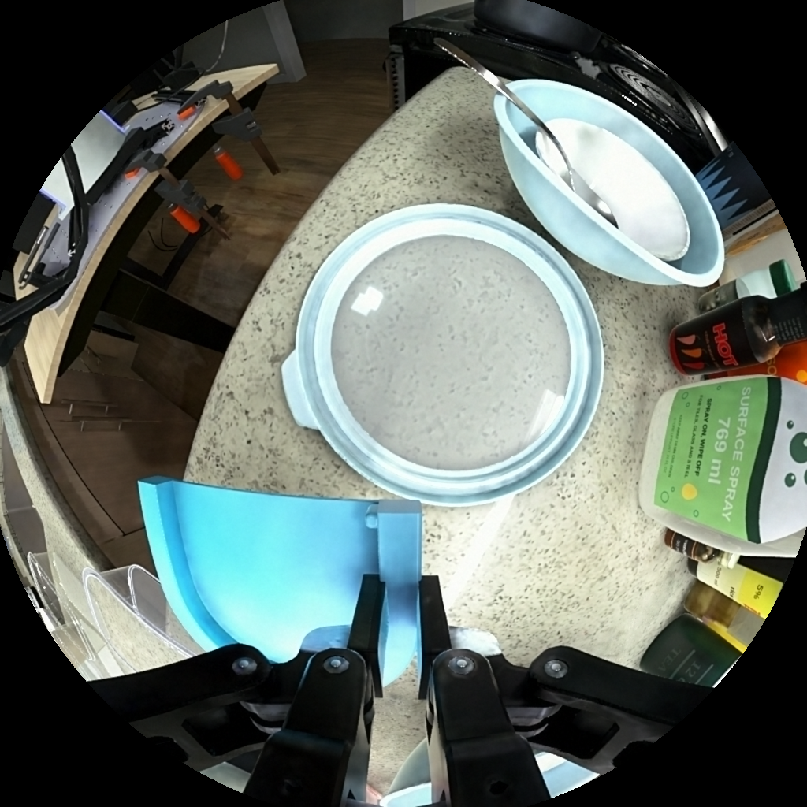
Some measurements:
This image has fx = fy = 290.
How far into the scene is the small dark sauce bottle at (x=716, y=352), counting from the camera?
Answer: 0.115 metres.
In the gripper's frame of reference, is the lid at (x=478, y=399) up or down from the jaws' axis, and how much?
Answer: Up by 0.070 metres.
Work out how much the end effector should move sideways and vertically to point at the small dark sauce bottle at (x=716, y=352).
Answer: Right by 0.219 metres, up by 0.102 metres.
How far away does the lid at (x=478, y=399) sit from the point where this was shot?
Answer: 0.166 metres.
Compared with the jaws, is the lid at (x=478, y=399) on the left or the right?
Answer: Right.
